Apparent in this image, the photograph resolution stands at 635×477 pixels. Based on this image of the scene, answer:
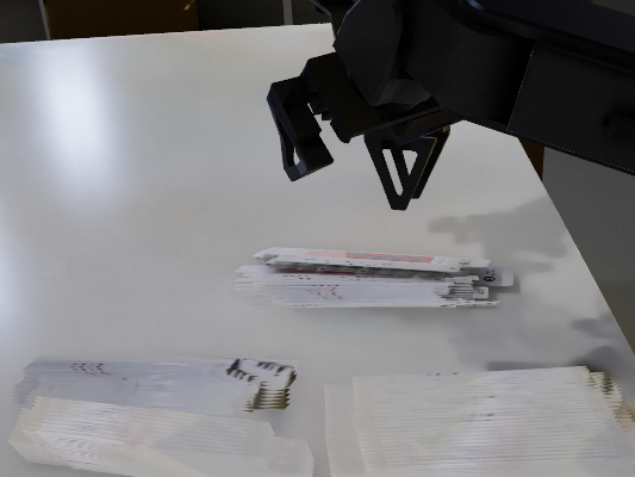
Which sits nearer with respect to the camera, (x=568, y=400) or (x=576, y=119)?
(x=576, y=119)

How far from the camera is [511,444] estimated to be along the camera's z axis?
2.290ft

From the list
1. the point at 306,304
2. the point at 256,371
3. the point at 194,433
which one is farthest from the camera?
the point at 306,304

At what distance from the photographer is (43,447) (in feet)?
2.53

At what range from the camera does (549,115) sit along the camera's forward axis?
558 millimetres

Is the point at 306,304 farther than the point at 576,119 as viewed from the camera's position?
Yes

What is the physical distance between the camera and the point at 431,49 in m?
0.58

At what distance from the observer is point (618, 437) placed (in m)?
0.71

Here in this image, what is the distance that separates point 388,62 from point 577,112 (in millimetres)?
123

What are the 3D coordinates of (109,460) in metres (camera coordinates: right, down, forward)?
(-0.165, 0.176, 0.765)

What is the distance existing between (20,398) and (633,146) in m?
0.56

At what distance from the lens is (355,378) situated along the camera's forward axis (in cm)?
79.8

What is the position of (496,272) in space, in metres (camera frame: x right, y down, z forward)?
(0.186, 0.035, 1.003)

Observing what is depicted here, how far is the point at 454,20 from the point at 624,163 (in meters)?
0.13

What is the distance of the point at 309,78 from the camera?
0.67 meters

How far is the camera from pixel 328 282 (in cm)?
96.0

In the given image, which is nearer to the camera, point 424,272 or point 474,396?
point 474,396

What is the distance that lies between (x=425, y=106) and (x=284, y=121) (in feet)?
0.33

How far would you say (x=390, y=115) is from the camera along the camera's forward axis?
0.67 m

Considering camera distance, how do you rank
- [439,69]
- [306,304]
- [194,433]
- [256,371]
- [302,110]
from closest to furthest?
1. [439,69]
2. [302,110]
3. [194,433]
4. [256,371]
5. [306,304]

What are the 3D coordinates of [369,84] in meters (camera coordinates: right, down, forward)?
(0.034, -0.101, 0.629)

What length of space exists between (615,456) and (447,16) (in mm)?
340

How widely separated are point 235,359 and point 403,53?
0.39 m
